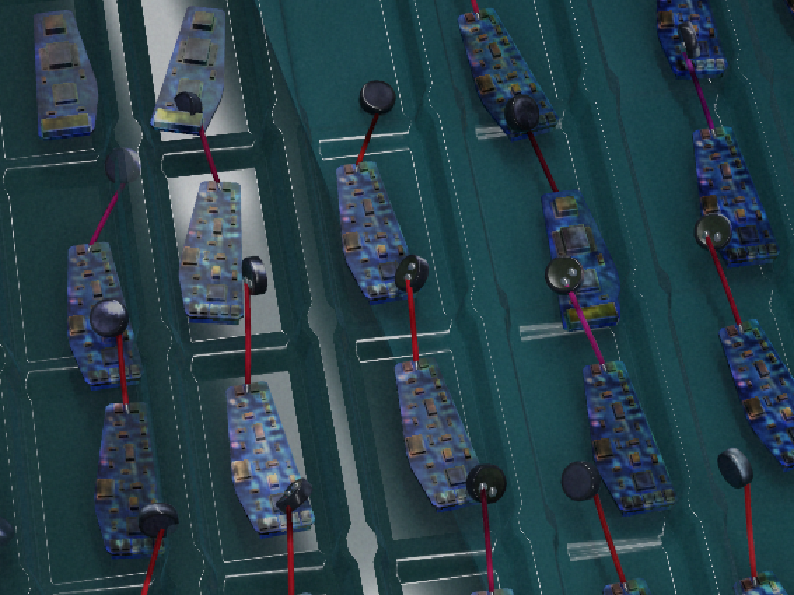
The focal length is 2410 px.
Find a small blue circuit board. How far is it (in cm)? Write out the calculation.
Pixel: (62, 114)
Opposite edges: (36, 76), (93, 73)
Apparent span = sqrt((93 - 36)^2 + (76 - 73)^2) = 57 px
Real span ≈ 1.0 cm
Depth = focal length * real span / apparent span = 2410 * 1.0 / 57 = 42.3 cm
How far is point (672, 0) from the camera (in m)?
0.448
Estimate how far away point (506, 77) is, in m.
0.440
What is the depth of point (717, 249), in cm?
41.9
